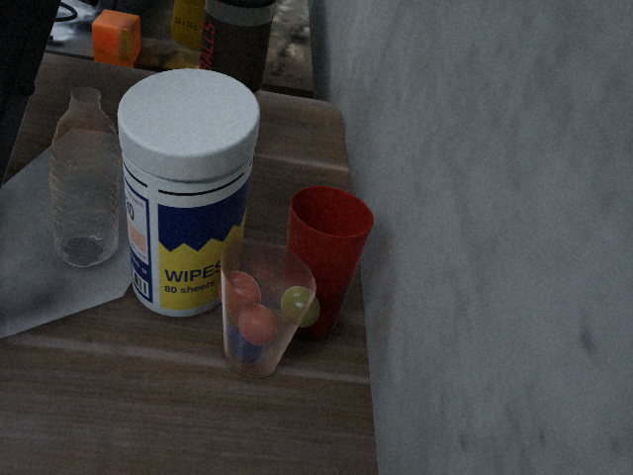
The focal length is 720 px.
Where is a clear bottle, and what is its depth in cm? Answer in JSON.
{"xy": [79, 131], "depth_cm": 61.9}
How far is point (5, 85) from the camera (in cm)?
52.9
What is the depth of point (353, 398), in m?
0.666
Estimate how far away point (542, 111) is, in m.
0.397
